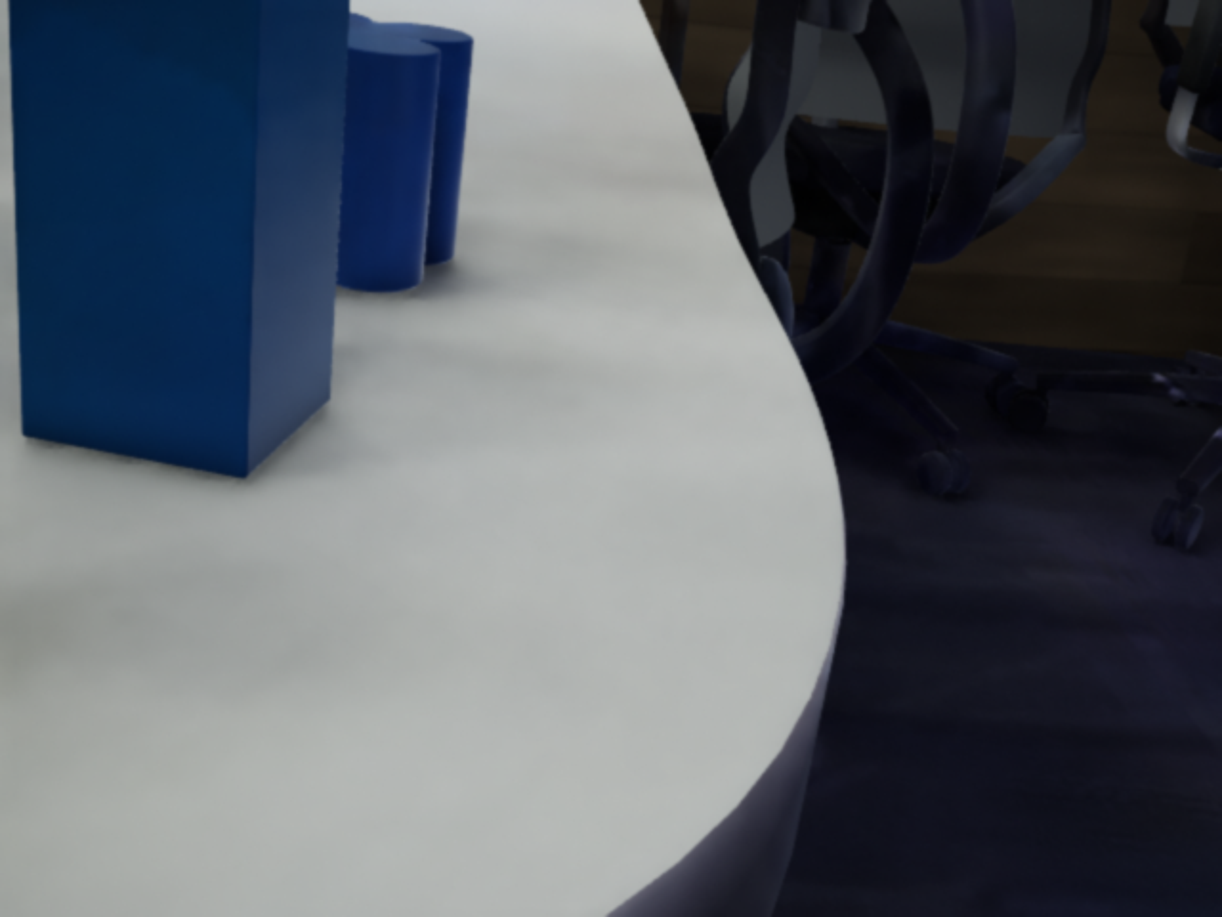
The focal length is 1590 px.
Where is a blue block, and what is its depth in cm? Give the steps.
Position in the image: (184, 264)
Edge pixels: (15, 239), (337, 239)
Span in pixels = 337 - 15 = 322 px
Actual span ≈ 3.9 cm
Depth = focal length × actual span / span in pixels = 1590 × 3.9 / 322 = 19.3 cm
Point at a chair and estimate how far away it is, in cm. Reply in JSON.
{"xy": [751, 121], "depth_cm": 122.0}
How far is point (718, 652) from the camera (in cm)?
16.7
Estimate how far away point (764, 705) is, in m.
0.158
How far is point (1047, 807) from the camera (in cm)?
150.1
